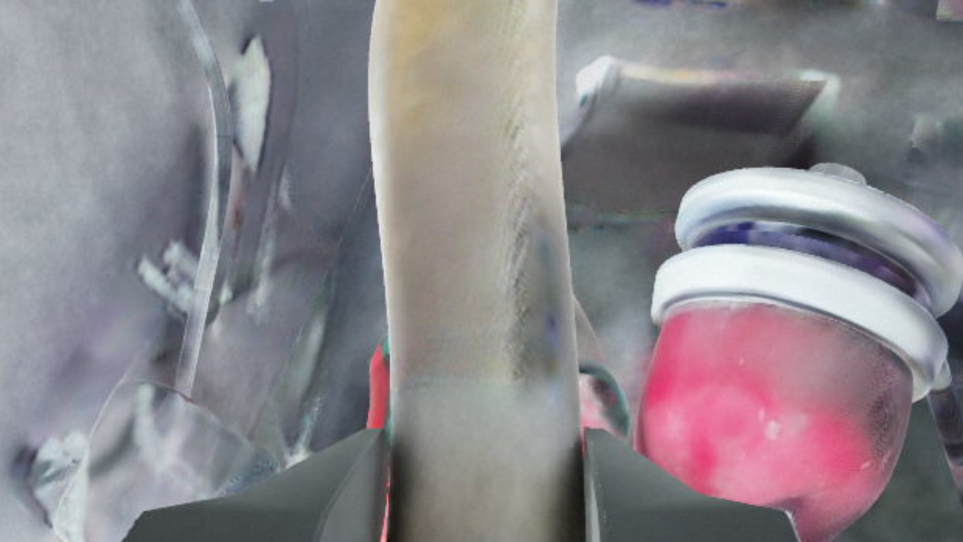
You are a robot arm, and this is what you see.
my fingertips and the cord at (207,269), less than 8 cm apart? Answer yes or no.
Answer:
no
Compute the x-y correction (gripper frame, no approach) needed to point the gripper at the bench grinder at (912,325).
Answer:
right: 6.9 cm, then down: 1.8 cm
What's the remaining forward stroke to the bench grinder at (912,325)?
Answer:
10.4 cm
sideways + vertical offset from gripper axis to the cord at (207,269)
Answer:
left: 7.1 cm, then down: 2.8 cm
